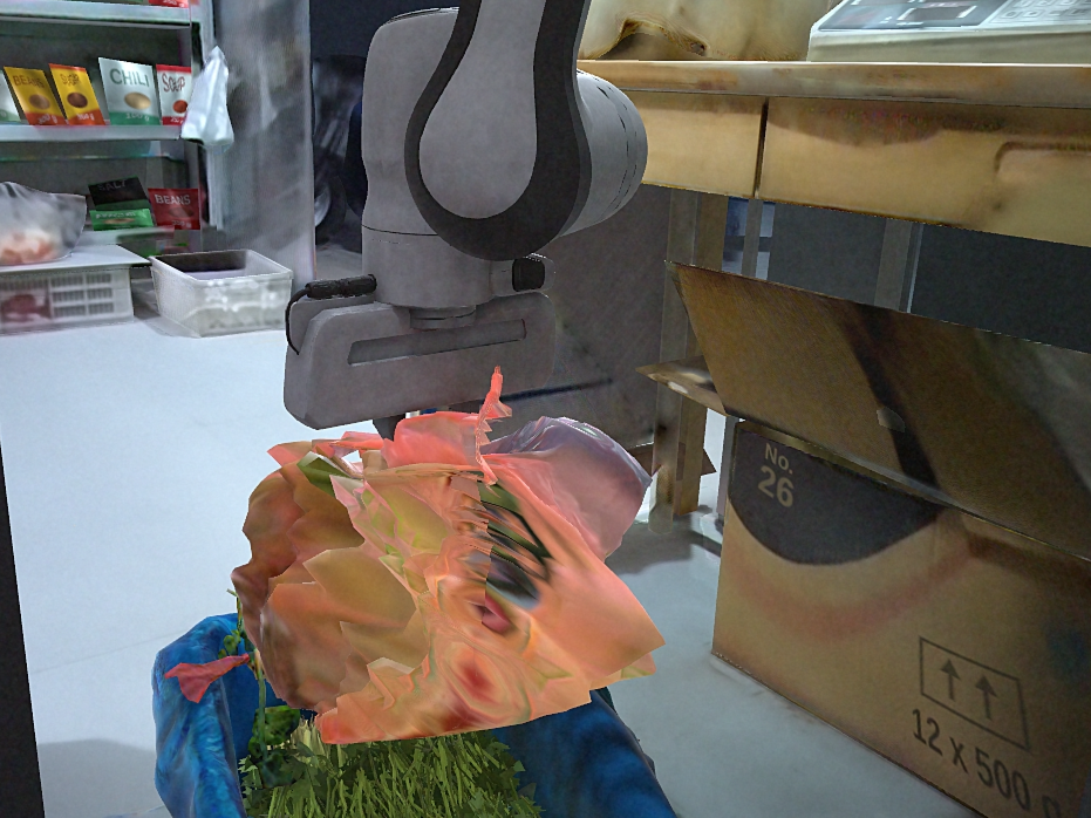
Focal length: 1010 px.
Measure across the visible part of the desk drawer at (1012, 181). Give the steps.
Real size: about 8.6 cm
Edges: (1010, 235), (1015, 106)
Size in the image = sqrt((1015 - 1010)^2 + (235 - 106)^2) = 129 px
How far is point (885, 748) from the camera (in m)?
1.136
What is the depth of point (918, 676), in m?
1.069
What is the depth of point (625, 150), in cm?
57.6
